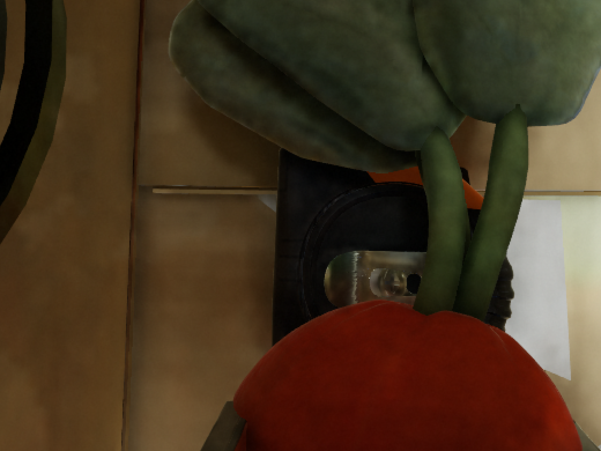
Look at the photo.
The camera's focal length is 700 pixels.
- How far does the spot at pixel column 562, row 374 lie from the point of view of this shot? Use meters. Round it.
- 0.22 meters
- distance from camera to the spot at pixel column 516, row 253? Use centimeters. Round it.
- 22 centimeters
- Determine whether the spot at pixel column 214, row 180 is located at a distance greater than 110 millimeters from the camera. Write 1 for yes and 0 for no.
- 1
